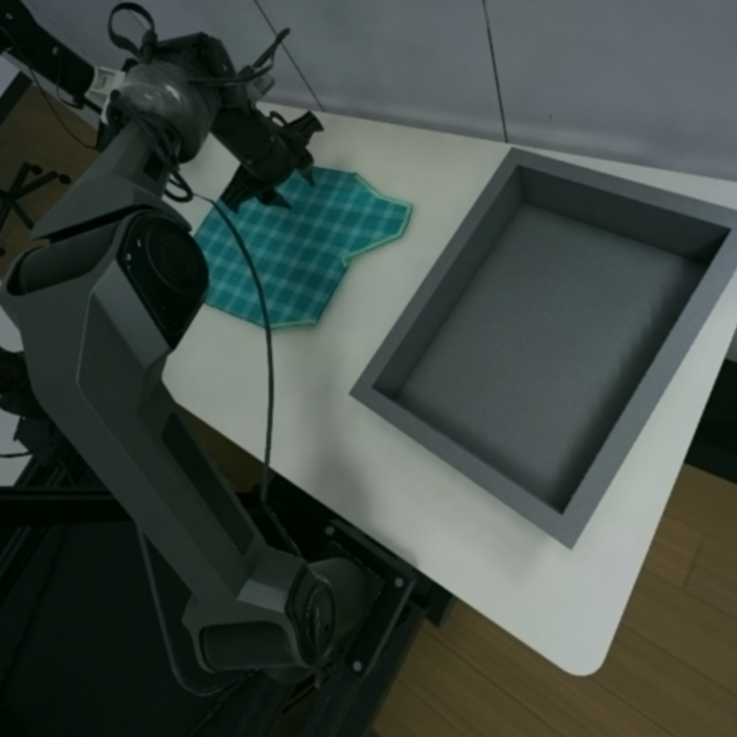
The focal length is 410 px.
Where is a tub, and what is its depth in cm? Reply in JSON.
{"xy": [608, 256], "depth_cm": 52.2}
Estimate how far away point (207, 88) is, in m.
0.353
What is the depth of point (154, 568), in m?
0.605
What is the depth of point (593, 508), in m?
0.380
